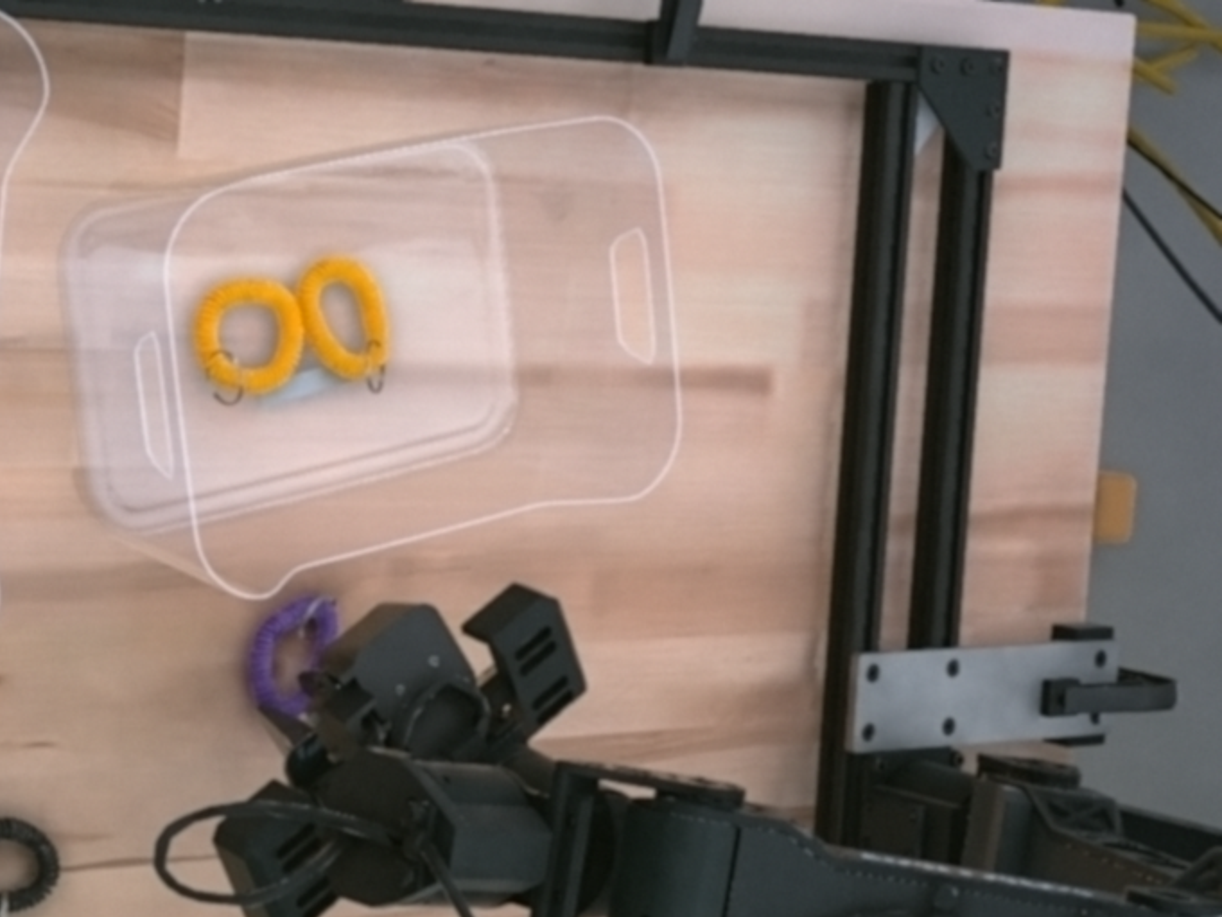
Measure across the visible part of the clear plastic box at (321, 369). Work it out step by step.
Physical size ≈ 27.3 cm
Opposite edges: (73, 416), (672, 305)
Size in the image = √((672 - 73)² + (416 - 305)²) = 609 px
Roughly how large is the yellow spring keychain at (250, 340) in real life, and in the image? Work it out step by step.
Physical size ≈ 5.2 cm
Opposite edges: (227, 282), (270, 389)
Size in the image = √((270 - 227)² + (389 - 282)²) = 115 px
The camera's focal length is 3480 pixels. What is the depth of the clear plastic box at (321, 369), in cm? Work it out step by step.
Depth = focal length × physical size / size in the image = 3480 × 27.3 / 609 = 156.0 cm
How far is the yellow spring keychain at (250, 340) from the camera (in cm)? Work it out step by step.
Depth = focal length × physical size / size in the image = 3480 × 5.2 / 115 = 157.4 cm
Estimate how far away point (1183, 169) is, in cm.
307.8
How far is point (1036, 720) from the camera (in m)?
1.805
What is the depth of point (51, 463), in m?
1.486
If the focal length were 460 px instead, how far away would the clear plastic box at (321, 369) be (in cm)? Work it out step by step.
Depth = focal length × physical size / size in the image = 460 × 27.3 / 609 = 20.6 cm
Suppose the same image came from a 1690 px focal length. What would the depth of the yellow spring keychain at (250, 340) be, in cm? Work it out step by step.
Depth = focal length × physical size / size in the image = 1690 × 5.2 / 115 = 76.4 cm
